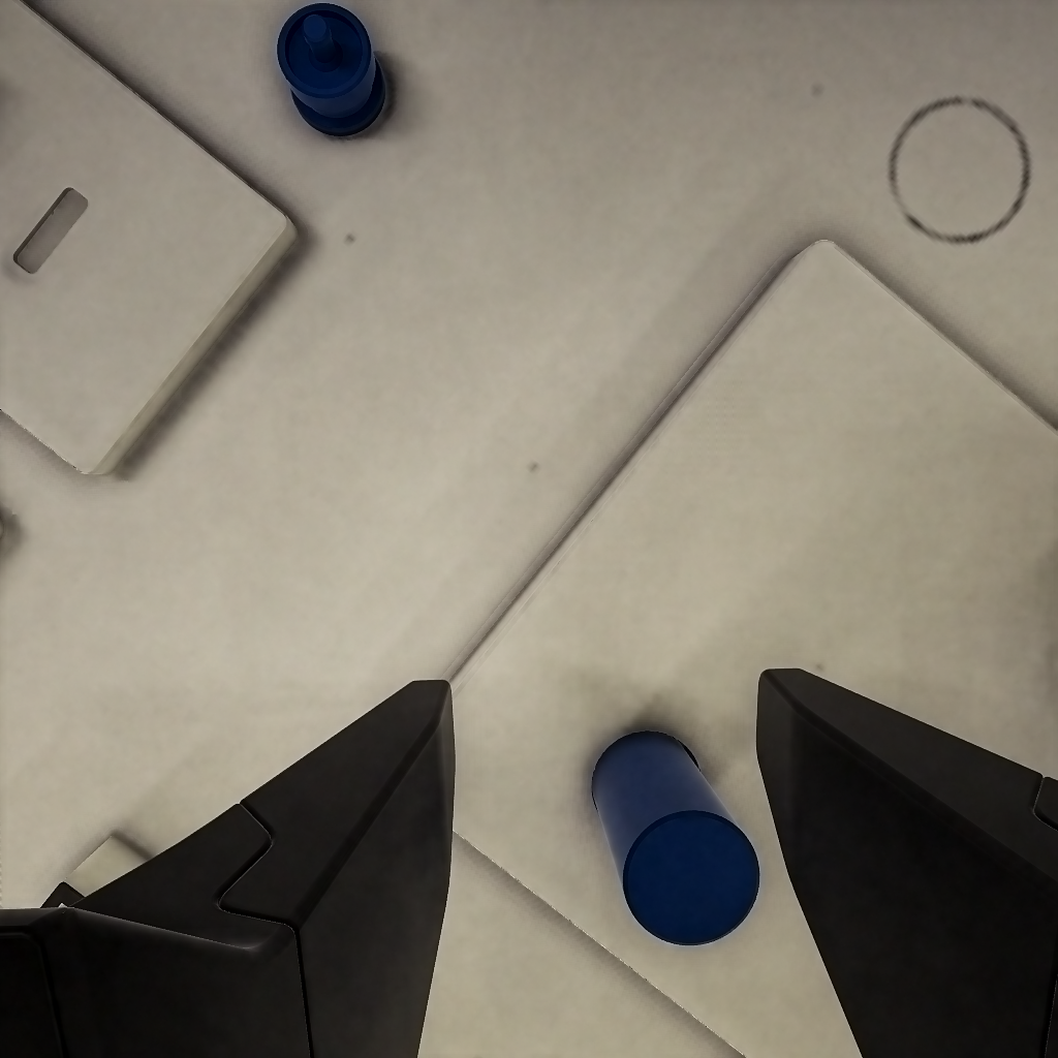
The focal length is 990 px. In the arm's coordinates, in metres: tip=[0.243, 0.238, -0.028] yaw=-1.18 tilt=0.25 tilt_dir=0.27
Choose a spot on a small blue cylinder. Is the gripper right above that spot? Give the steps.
Small blue cylinder: pixel (317, 52)
Where the gripper would land: (572, 652)
Error right in the picture ≈ -0.034 m
Error up in the picture ≈ 0.088 m
Picture right, in the arm's axes = (cos(yaw), sin(yaw)) = (cos(-1.18), sin(-1.18)) = (0.381, -0.925)
Picture up, in the arm's axes = (-sin(yaw), cos(yaw)) = (0.925, 0.381)
Move = error right × picture right + error up × picture up = -0.034 × (0.381, -0.925) + 0.088 × (0.925, 0.381) = (0.068, 0.065) m
Goal = tip + move = (0.243, 0.238) + (0.068, 0.065) = (0.311, 0.303) m
Distance to move = √(0.068² + 0.065²) = 0.094 m
Lined up (within 0.02 m)? 0.094 ≥ 0.02, so no
